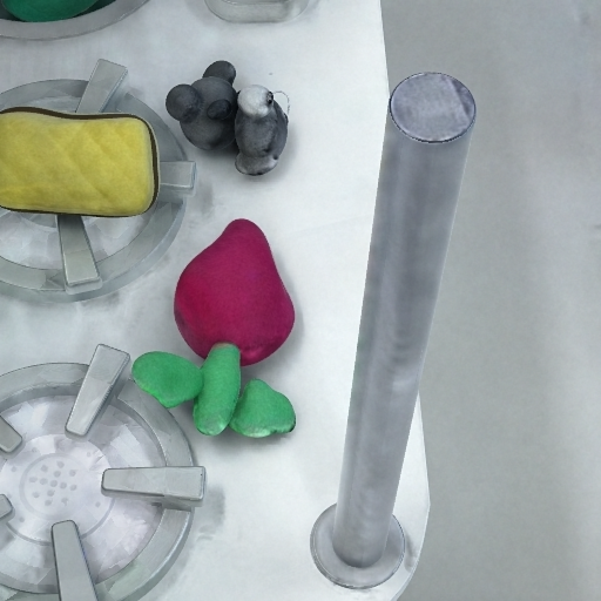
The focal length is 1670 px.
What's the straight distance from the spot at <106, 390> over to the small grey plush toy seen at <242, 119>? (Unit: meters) approx. 0.167 m
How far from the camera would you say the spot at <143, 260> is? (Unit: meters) approx. 0.844 m
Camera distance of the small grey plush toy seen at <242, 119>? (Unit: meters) approx. 0.866 m
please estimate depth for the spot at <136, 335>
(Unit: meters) approx. 0.837 m
